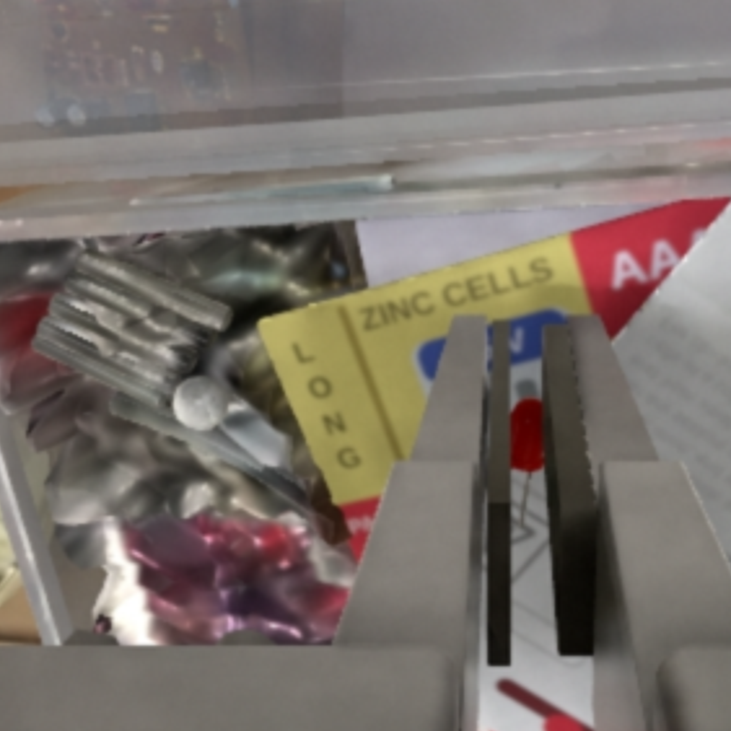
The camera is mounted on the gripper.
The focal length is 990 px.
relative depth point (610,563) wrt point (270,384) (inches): -4
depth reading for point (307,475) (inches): 7
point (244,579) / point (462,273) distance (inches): 3
